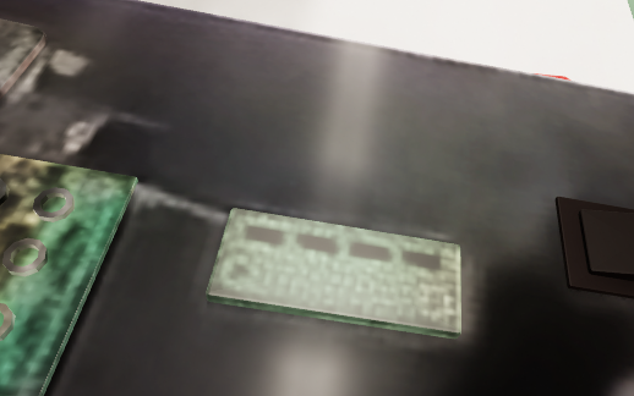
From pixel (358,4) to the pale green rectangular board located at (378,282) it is 18.8 cm.
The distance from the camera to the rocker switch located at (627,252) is 11.3 cm.
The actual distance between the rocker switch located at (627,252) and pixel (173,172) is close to 9.7 cm.
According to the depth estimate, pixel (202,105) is 13.2 cm from the camera.
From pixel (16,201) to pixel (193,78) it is 4.8 cm.
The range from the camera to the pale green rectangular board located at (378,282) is 10.6 cm.
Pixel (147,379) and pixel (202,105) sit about 6.2 cm from each other.
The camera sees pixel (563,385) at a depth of 10.1 cm.
